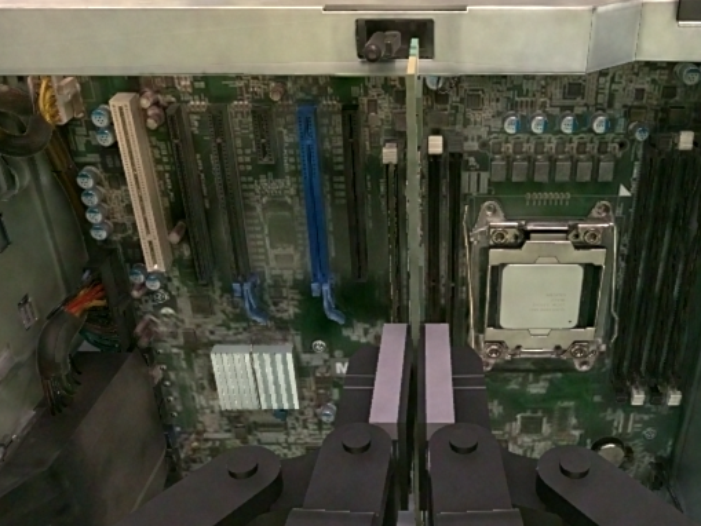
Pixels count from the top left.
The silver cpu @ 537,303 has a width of 44 mm.
